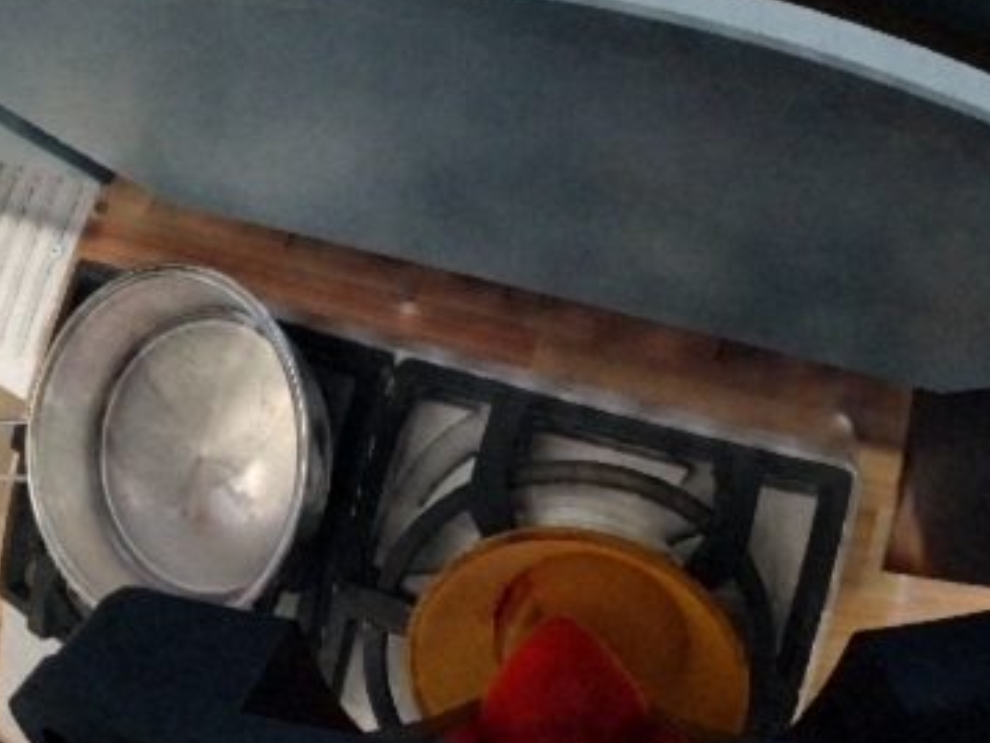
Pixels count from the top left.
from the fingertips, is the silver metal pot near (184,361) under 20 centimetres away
Yep.
